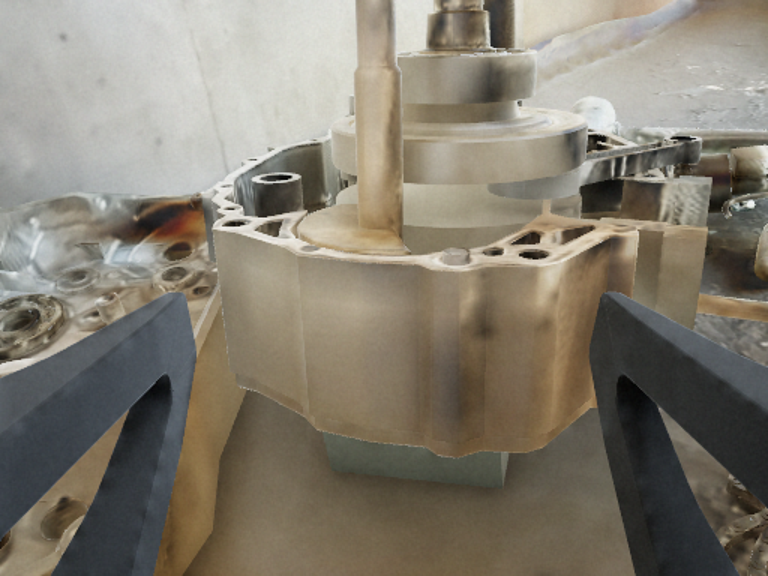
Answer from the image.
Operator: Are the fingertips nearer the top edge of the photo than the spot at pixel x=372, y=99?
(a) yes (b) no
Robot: b
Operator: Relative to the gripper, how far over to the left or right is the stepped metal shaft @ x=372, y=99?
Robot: 0.2 in to the left
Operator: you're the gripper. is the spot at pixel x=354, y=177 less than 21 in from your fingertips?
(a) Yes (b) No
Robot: a
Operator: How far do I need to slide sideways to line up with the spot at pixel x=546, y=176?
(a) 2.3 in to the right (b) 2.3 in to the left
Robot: a
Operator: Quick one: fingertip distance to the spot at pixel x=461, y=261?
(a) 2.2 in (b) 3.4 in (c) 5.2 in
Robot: b
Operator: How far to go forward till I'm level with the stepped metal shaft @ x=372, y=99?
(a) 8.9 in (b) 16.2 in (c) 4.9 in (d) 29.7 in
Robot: c
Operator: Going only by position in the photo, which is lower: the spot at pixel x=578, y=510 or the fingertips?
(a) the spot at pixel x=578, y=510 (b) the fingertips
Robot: a
